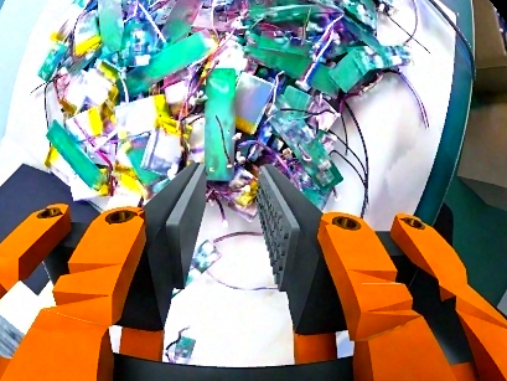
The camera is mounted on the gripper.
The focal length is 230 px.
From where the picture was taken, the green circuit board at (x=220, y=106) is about five inches away.
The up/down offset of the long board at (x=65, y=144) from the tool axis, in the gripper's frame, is one inch up.
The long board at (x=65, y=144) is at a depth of five inches.
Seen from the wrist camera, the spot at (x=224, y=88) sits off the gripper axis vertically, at two inches up.
